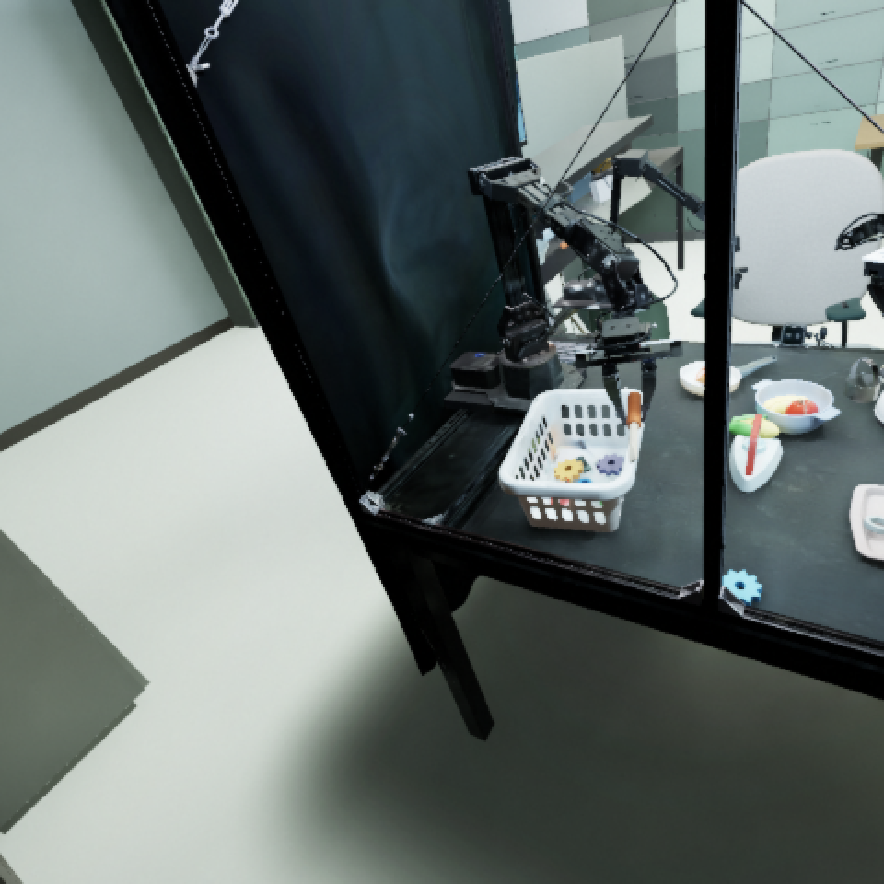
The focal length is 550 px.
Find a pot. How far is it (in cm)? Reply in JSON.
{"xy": [816, 420], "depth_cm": 90.8}
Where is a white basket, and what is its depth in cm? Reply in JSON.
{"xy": [597, 518], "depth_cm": 87.1}
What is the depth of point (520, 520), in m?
0.911
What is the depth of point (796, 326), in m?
1.161
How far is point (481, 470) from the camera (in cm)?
101.4
